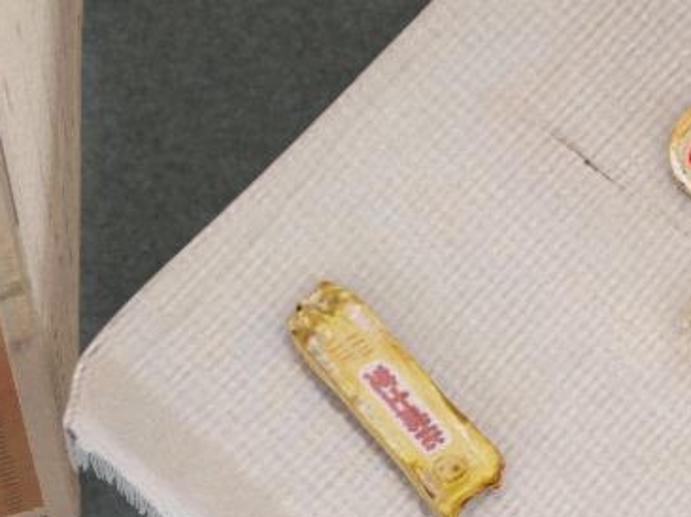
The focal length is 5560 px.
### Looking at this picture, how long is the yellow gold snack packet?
0.6 feet

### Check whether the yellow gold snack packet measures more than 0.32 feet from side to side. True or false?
False

